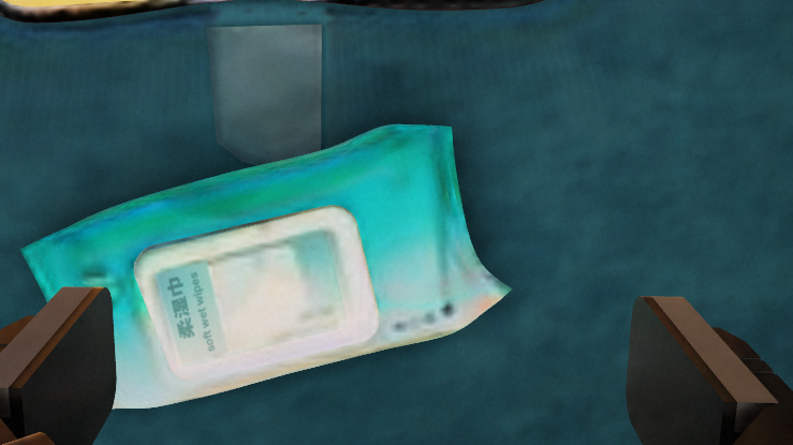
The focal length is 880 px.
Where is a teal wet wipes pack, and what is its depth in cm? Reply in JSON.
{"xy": [199, 324], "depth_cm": 39.6}
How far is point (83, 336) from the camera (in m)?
0.130
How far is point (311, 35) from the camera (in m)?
0.414
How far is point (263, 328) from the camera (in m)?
0.396
